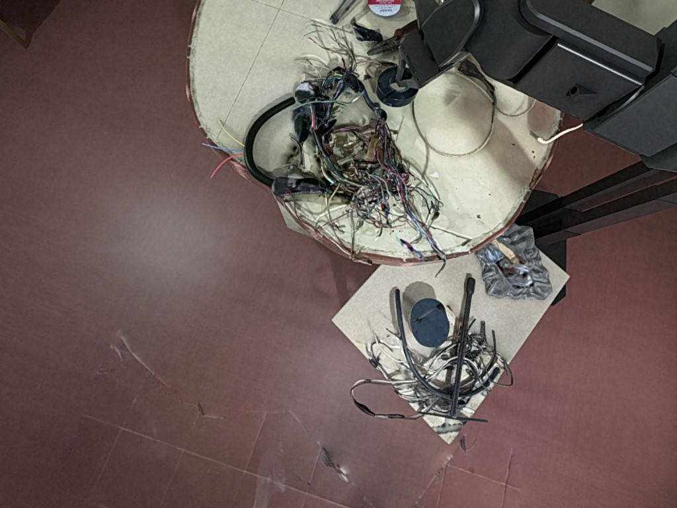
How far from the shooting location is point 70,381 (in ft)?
4.46

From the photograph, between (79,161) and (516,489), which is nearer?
(516,489)

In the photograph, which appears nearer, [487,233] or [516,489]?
[487,233]

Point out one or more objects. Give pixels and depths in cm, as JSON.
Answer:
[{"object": "black electrical tape roll", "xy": [394, 100], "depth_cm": 46.2}, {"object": "multicoloured wiring harness", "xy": [399, 175], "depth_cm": 42.4}, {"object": "crumpled grey plastic packet", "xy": [506, 265], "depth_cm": 74.6}, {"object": "dark blue-grey disc", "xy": [433, 313], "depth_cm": 66.9}]

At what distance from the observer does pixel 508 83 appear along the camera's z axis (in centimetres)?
33.9

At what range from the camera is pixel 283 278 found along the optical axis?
152.7cm

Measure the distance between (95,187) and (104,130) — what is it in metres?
0.37

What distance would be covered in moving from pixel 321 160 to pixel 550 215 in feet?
3.71

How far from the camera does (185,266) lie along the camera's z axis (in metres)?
1.50

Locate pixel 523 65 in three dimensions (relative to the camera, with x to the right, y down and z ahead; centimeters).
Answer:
(21.7, -22.1, 31.8)

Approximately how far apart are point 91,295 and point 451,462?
208.4 centimetres

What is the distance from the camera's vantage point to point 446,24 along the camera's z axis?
1.074ft

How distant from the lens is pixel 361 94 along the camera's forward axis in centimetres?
50.5

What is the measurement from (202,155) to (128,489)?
1.75 metres

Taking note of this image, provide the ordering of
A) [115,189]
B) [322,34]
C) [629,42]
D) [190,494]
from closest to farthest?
[629,42]
[322,34]
[190,494]
[115,189]

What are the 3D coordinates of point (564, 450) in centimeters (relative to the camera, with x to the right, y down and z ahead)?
(120.7, 104.4, 144.3)

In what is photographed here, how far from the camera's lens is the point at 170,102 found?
1.70m

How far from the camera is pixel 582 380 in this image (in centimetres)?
152.1
